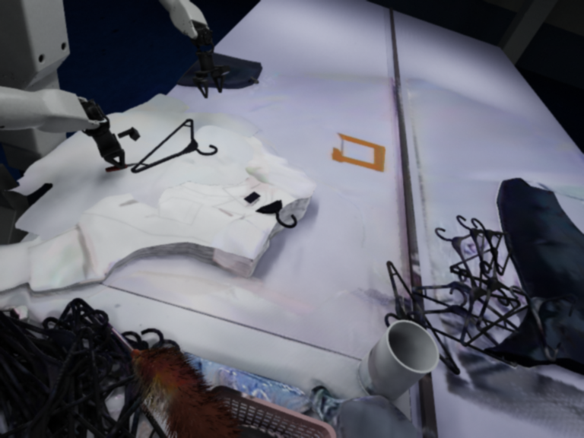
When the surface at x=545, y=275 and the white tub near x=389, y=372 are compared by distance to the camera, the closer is the white tub near x=389, y=372.
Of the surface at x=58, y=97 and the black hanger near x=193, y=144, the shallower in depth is the surface at x=58, y=97.
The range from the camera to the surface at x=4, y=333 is 36.3 inches.
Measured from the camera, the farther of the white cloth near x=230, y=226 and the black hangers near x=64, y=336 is the white cloth.
